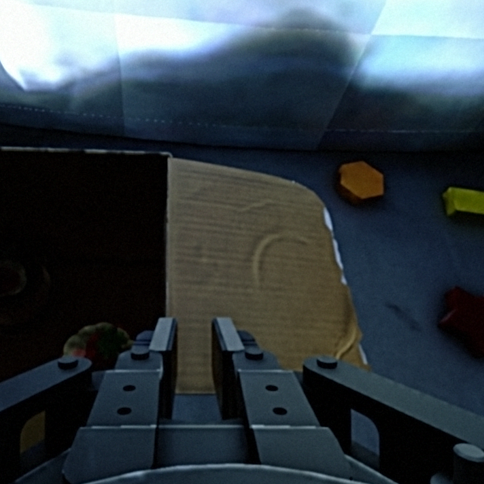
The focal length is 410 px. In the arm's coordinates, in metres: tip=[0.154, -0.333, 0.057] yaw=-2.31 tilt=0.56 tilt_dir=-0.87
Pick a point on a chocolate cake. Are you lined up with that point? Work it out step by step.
Chocolate cake: at (8, 304)
Where the gripper would land: (185, 371)
Offset right in the image ≈ -0.126 m
Offset up in the image ≈ 0.065 m
Image right, in the arm's axes = (cos(yaw), sin(yaw)) = (cos(-2.31), sin(-2.31)) = (-0.674, -0.739)
Image up, in the arm's axes = (-sin(yaw), cos(yaw)) = (0.739, -0.674)
Move = offset right · image right + offset up · image up = -0.126 · (-0.674, -0.739) + 0.065 · (0.739, -0.674) = (0.133, 0.049) m
New position = tip + move = (0.154, -0.333) + (0.133, 0.049) = (0.287, -0.284) m
Length of the move = √(0.133² + 0.049²) = 0.142 m
Lined up (within 0.02 m)? 0.142 ≥ 0.02, so no
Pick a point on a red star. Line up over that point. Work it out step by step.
Red star: at (483, 321)
Where the gripper would land: (185, 371)
Offset right in the image ≈ 0.281 m
Offset up in the image ≈ 0.068 m
Image right, in the arm's axes = (cos(yaw), sin(yaw)) = (cos(-2.31), sin(-2.31)) = (-0.674, -0.739)
Image up, in the arm's axes = (-sin(yaw), cos(yaw)) = (0.739, -0.674)
Move = offset right · image right + offset up · image up = 0.281 · (-0.674, -0.739) + 0.068 · (0.739, -0.674) = (-0.139, -0.253) m
New position = tip + move = (0.154, -0.333) + (-0.139, -0.253) = (0.015, -0.586) m
Length of the move = √((-0.139)² + (-0.253)²) = 0.289 m
Lined up before moving (within 0.02 m)? 0.289 ≥ 0.02, so no
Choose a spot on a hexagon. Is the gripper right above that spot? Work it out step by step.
Hexagon: at (359, 187)
Where the gripper would land: (185, 371)
Offset right in the image ≈ 0.199 m
Offset up in the image ≈ 0.210 m
Image right, in the arm's axes = (cos(yaw), sin(yaw)) = (cos(-2.31), sin(-2.31)) = (-0.674, -0.739)
Image up, in the arm's axes = (-sin(yaw), cos(yaw)) = (0.739, -0.674)
Move = offset right · image right + offset up · image up = 0.199 · (-0.674, -0.739) + 0.210 · (0.739, -0.674) = (0.021, -0.289) m
New position = tip + move = (0.154, -0.333) + (0.021, -0.289) = (0.175, -0.622) m
Length of the move = √(0.021² + (-0.289)²) = 0.290 m
Lined up (within 0.02 m)? 0.290 ≥ 0.02, so no
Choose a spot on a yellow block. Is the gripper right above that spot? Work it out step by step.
Yellow block: at (468, 209)
Where the gripper would land: (185, 371)
Offset right in the image ≈ 0.312 m
Offset up in the image ≈ 0.187 m
Image right, in the arm's axes = (cos(yaw), sin(yaw)) = (cos(-2.31), sin(-2.31)) = (-0.674, -0.739)
Image up, in the arm's axes = (-sin(yaw), cos(yaw)) = (0.739, -0.674)
Move = offset right · image right + offset up · image up = 0.312 · (-0.674, -0.739) + 0.187 · (0.739, -0.674) = (-0.072, -0.357) m
New position = tip + move = (0.154, -0.333) + (-0.072, -0.357) = (0.082, -0.690) m
Length of the move = √((-0.072)² + (-0.357)²) = 0.364 m
Lined up (within 0.02 m)? 0.364 ≥ 0.02, so no
